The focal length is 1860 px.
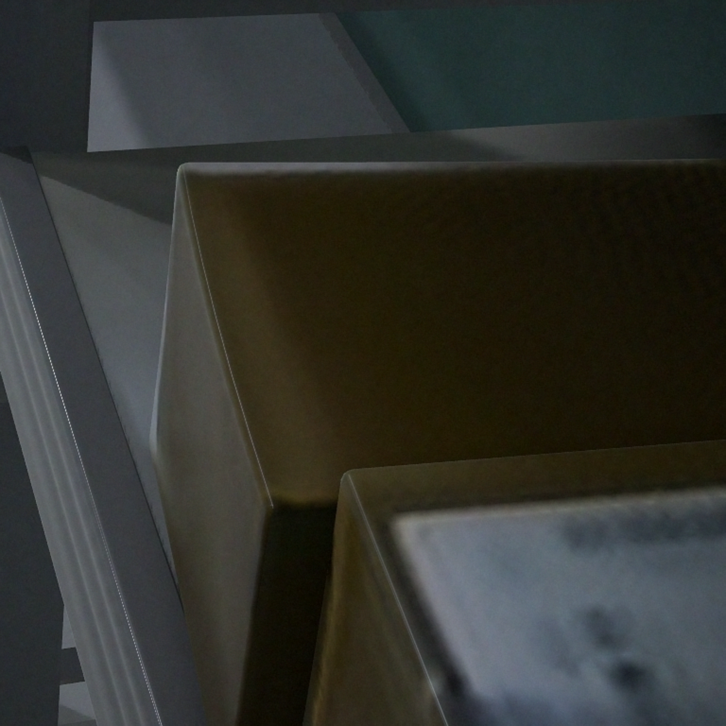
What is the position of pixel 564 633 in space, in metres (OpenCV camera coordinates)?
(0.032, 0.043, 0.296)

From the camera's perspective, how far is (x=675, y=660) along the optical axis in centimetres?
29.5

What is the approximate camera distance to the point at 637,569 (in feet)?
1.018

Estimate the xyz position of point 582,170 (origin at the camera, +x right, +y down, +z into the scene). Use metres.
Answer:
(0.051, -0.045, 0.432)

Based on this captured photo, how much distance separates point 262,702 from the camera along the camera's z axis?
14.19 inches

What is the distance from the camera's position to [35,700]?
0.729 m

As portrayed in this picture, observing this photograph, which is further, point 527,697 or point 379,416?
point 379,416

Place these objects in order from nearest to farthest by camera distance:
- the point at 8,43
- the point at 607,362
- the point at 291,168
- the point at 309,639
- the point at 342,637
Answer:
the point at 342,637
the point at 309,639
the point at 607,362
the point at 291,168
the point at 8,43

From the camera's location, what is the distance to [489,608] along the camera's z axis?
0.979 ft

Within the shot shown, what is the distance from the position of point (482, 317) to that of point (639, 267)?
0.142ft

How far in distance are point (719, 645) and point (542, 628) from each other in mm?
29

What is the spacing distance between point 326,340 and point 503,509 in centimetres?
6.7

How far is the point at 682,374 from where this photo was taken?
376 mm

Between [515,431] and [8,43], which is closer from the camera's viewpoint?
[515,431]

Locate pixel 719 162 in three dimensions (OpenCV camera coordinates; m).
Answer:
(0.085, -0.048, 0.443)

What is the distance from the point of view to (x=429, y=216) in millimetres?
409

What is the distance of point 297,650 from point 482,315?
8.1 centimetres

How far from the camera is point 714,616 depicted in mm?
304

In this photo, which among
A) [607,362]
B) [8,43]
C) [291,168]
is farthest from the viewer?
[8,43]

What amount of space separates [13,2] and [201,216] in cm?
17.1

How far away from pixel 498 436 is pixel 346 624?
51mm

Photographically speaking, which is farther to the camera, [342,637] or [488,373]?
[488,373]

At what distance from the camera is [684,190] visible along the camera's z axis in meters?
0.432
